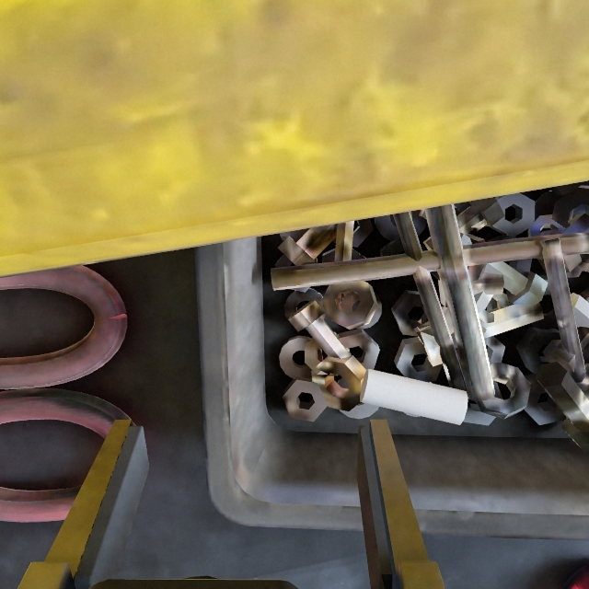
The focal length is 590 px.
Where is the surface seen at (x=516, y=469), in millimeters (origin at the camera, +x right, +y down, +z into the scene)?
(81, 64, 213)

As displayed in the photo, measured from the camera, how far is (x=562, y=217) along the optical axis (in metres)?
0.212

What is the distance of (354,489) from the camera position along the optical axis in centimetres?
20.2

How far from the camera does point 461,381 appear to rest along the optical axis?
0.705 ft

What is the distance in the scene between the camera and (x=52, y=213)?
0.109 metres

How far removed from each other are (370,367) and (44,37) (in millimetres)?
162

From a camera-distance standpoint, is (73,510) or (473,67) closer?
(473,67)

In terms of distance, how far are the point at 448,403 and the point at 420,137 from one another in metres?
0.118

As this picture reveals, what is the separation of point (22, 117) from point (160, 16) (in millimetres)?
29

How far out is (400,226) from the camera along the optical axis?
0.666ft

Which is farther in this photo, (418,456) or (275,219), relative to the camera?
(418,456)

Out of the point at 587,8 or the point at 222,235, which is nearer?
the point at 587,8

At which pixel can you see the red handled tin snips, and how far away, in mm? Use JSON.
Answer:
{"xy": [57, 400], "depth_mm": 237}

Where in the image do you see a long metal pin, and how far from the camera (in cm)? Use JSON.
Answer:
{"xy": [395, 266], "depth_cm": 20.4}

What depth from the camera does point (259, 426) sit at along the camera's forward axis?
0.226m

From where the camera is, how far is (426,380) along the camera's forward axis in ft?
0.736

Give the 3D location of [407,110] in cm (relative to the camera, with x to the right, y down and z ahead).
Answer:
(1.9, -3.2, 10.1)

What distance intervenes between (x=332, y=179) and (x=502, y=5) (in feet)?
0.131

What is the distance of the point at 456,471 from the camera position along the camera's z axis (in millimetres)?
212
